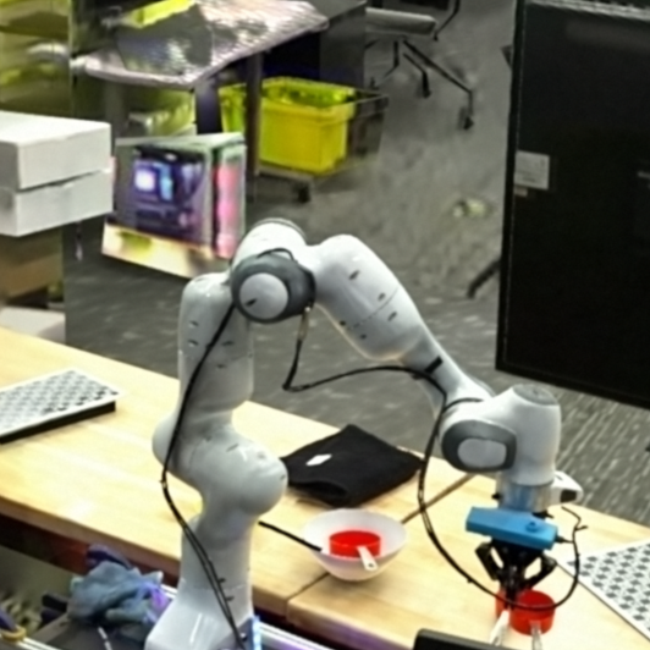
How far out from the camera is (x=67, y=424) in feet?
12.997

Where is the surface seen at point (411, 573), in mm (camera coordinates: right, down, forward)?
(144, 414, 3451)

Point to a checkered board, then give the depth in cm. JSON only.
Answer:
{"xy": [49, 402], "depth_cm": 398.2}

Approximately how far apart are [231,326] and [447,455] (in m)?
0.372

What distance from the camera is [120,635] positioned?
3.308 m

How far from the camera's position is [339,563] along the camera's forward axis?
334.8 cm

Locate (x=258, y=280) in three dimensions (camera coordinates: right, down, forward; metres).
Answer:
(-0.093, -0.062, 2.902)

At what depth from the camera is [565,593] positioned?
11.164 feet

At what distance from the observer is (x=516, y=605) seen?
301.7 centimetres

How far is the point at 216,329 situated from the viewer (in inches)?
116.51

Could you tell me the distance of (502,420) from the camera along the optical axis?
9.992 ft

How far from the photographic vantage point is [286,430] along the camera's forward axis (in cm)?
396.7

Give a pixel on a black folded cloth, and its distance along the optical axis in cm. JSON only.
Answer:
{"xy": [363, 456], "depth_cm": 375.8}
